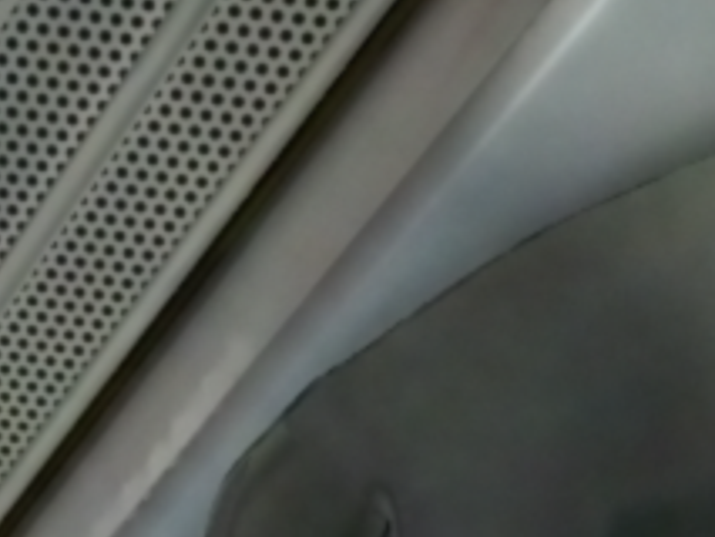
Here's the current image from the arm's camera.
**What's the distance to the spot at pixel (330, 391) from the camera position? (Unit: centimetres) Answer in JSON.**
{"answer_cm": 15.3}

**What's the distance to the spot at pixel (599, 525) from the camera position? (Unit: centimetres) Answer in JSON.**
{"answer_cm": 13.9}

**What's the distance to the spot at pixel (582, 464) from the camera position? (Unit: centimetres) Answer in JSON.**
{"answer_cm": 14.3}

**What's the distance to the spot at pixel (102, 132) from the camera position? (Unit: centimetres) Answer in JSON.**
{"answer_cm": 31.8}

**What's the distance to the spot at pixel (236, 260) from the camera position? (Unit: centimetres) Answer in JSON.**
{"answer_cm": 33.5}

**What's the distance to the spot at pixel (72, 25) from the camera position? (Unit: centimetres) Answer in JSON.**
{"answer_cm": 30.7}

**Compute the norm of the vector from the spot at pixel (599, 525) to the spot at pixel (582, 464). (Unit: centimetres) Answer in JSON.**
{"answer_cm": 0.7}

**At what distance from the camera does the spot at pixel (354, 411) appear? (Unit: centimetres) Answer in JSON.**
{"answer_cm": 15.4}

